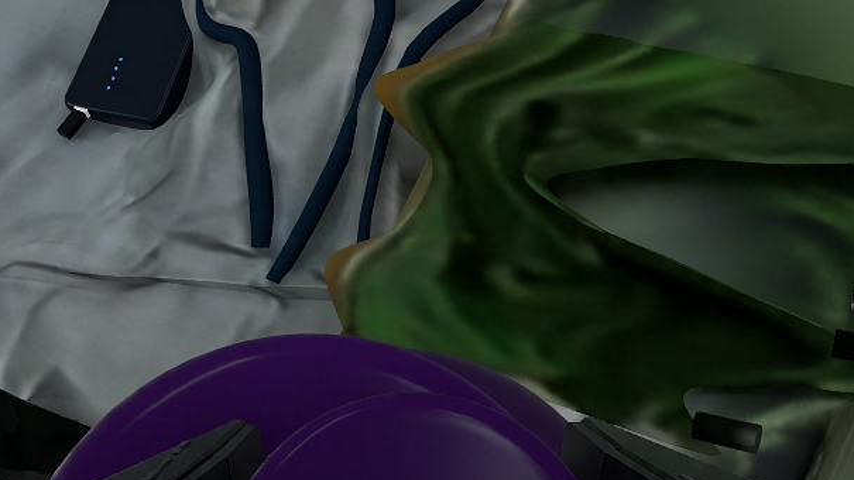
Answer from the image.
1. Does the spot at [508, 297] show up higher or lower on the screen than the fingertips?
higher
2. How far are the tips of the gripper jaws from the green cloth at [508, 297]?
0.353m
